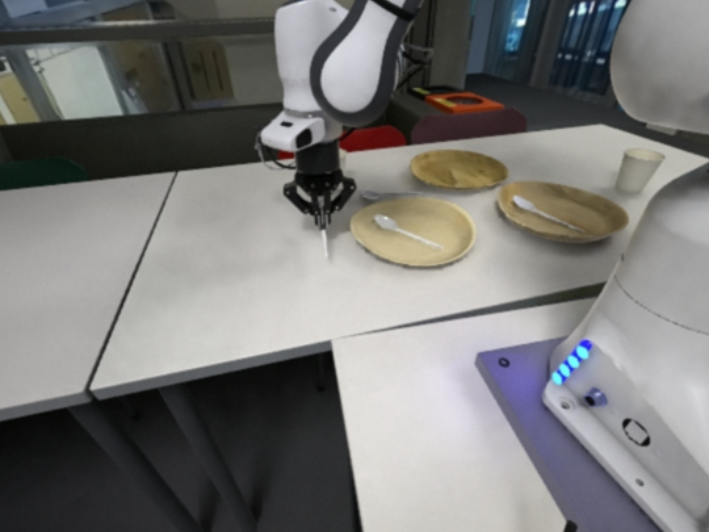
Measured from the camera, the farther of the point at (439, 210) and the brown plate at (456, 172) is the brown plate at (456, 172).
Of the white cup at (641, 174) and the point at (85, 511), the lower depth value goes to the white cup at (641, 174).
The point at (569, 196) lies at roughly 0.822 metres from the camera.
In the depth comparison of the point at (143, 180) and the point at (578, 405), the closer one is the point at (578, 405).
The camera sees the point at (265, 118) at a depth of 2.003 metres.
A string stretched from the white cup at (641, 174) to the point at (265, 118) would measure 1.802 metres.
Relative to the camera, the point at (71, 495) sits at a depth of 1.020 metres.
The point at (143, 180) and the brown plate at (456, 172) are 0.877 metres apart.
